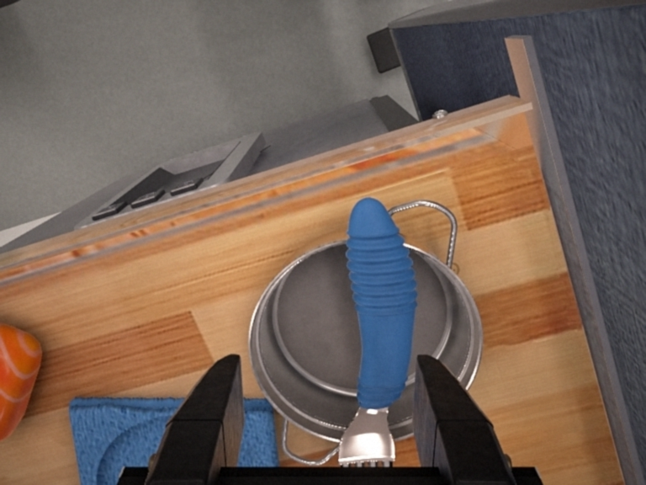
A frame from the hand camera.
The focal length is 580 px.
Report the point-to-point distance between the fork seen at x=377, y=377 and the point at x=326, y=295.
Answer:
Approximately 0.05m
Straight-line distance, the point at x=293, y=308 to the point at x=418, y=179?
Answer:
Approximately 0.08m
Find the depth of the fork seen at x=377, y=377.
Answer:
Approximately 0.24m
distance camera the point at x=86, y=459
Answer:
Approximately 0.30m
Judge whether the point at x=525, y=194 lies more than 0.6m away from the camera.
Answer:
No
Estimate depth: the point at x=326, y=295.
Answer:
Approximately 0.28m
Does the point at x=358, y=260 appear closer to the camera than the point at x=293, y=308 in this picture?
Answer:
Yes
